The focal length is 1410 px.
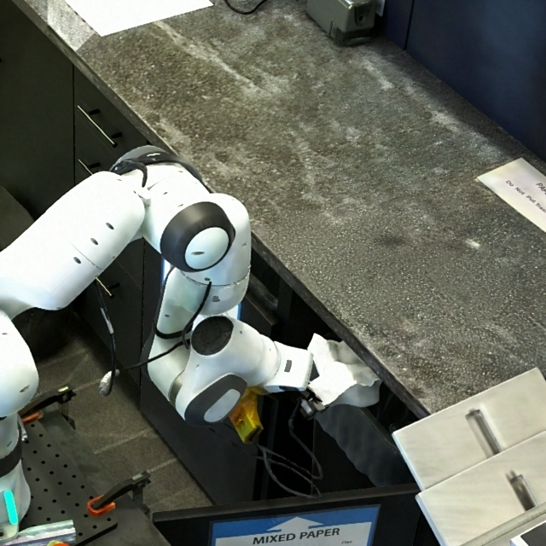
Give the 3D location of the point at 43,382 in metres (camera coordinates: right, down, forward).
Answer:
(-0.553, 0.264, 3.385)

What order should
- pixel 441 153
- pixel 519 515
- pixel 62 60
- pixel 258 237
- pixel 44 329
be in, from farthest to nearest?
pixel 44 329, pixel 62 60, pixel 441 153, pixel 258 237, pixel 519 515

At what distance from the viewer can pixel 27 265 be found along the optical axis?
6.085 ft

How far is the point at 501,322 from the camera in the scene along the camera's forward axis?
2.406 metres

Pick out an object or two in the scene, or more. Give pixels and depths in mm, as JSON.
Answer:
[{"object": "beige paper notice", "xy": [519, 192], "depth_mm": 2681}]

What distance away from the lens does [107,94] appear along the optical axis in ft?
9.349

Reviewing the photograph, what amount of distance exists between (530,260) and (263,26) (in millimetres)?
877

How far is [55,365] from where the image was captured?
343.2cm

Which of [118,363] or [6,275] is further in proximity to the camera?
[118,363]

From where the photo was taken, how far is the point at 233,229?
77.03 inches

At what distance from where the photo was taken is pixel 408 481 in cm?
249.2

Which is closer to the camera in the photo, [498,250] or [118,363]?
[498,250]

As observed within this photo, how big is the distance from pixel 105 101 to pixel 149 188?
1.025m

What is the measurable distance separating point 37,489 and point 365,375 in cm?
60.0

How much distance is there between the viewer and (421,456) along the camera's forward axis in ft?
6.868

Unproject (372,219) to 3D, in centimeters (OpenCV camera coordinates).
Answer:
(18.3, -9.8, 258.4)

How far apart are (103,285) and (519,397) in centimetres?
124.1

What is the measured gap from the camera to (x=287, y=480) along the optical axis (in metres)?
2.942
